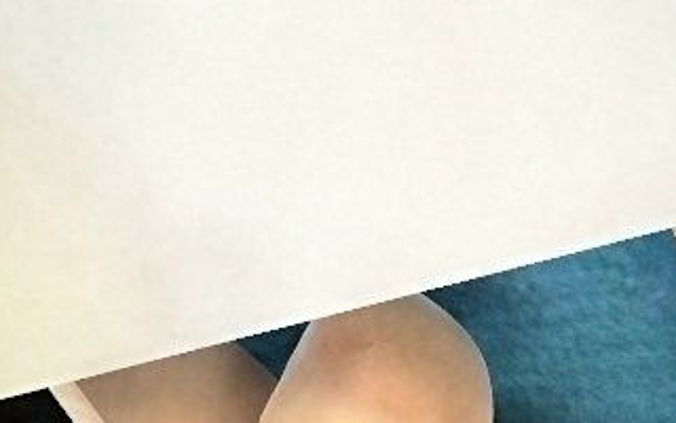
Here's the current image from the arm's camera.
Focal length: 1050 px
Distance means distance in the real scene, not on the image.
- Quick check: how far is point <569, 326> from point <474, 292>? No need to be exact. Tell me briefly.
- Somewhere around 0.02 m.
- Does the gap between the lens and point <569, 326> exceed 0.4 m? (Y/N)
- N
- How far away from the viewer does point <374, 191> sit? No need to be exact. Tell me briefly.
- It's about 0.12 m away.
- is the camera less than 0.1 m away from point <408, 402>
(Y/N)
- N
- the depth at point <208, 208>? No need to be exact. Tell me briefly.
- It's roughly 0.13 m from the lens.
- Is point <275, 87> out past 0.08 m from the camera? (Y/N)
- Y
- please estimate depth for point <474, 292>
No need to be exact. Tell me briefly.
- Roughly 0.19 m.
